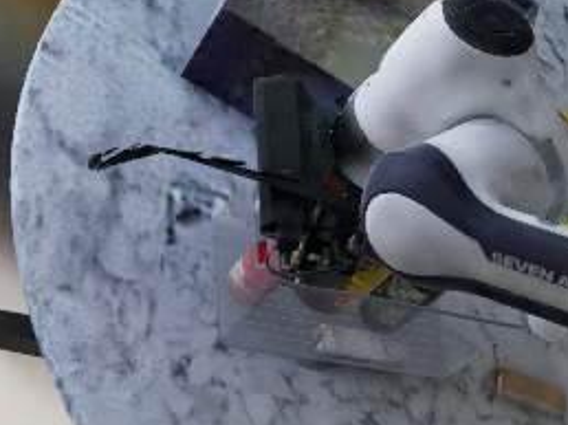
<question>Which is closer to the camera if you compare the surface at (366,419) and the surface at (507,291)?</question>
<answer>The surface at (507,291), by the look of it.</answer>
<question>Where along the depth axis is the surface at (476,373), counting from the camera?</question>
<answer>I'd say 1.36 m.</answer>
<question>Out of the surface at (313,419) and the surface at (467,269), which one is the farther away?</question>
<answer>The surface at (313,419), I'd say.</answer>
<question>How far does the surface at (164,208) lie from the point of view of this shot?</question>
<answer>Roughly 1.28 m from the viewpoint.</answer>
